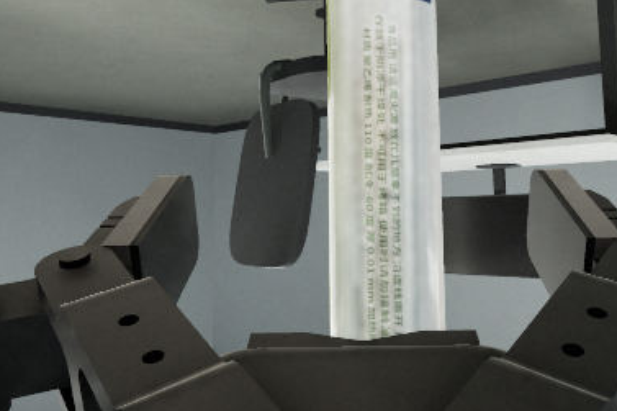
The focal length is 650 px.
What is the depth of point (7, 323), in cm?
9.9
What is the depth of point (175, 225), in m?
0.14
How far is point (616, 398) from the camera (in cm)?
6.8
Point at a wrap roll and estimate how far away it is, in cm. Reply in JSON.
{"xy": [364, 12], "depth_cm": 21.3}
